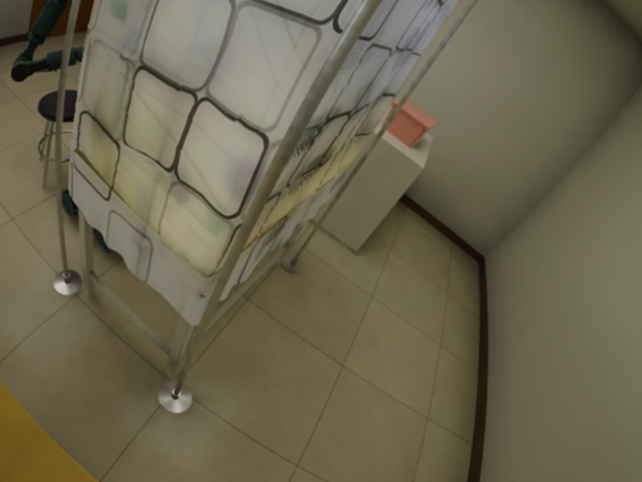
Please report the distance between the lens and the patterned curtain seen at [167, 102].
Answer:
24.2 inches
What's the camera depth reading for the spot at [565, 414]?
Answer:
48.1 inches
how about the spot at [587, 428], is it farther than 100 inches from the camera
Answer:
no
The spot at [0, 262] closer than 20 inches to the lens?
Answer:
no
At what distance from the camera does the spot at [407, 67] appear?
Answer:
45.7 inches
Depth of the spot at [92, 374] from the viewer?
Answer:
41.6 inches
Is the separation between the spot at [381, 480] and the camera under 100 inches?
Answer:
yes
